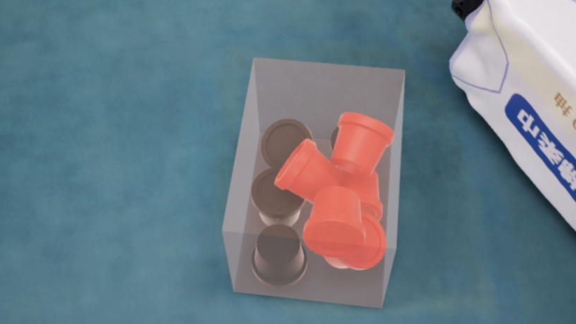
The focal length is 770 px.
[INFO] the clear box seen at [326, 231] camera depth: 37.3 cm.
[INFO] depth at the surface at [467, 48]: 45.4 cm.
[INFO] the clear box seen at [326, 231] to the surface at [490, 188] dist: 14.7 cm.
[INFO] the surface at [183, 259] or the surface at [160, 38] nearer camera: The surface at [183, 259].
